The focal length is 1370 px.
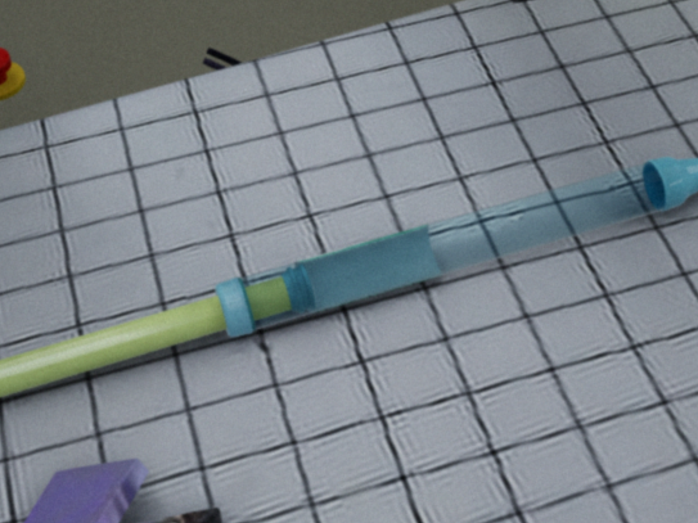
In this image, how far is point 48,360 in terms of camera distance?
739 mm

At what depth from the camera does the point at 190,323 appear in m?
0.749

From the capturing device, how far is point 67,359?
2.427 ft

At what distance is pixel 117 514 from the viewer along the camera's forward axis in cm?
66.4

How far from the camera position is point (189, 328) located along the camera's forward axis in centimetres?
74.9

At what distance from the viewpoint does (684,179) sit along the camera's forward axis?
2.582 feet

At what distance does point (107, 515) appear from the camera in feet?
2.161

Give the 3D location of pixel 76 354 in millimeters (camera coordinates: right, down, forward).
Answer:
(-145, 49, 740)

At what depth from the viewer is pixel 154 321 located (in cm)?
74.8

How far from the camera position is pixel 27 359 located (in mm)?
739

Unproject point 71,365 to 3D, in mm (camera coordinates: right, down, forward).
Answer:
(-148, 55, 741)
